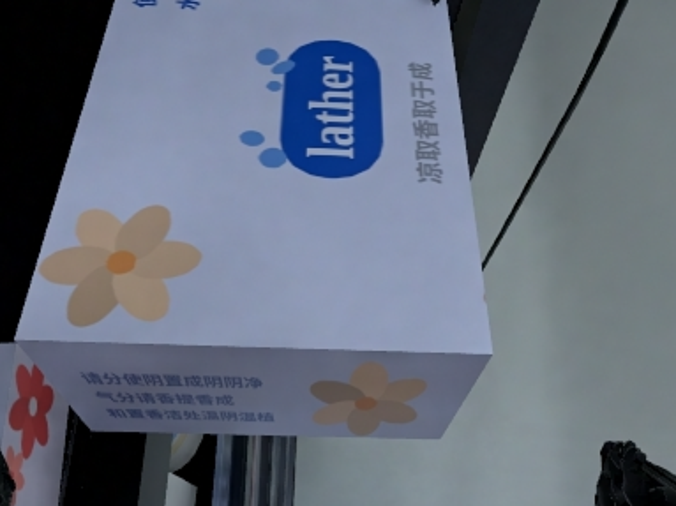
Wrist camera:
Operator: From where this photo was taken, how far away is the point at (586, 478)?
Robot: 1.23 m
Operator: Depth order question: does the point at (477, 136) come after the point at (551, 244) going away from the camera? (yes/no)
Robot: no
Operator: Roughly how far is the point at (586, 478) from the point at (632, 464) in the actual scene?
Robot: 1.29 m
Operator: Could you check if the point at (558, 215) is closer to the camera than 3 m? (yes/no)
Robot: yes
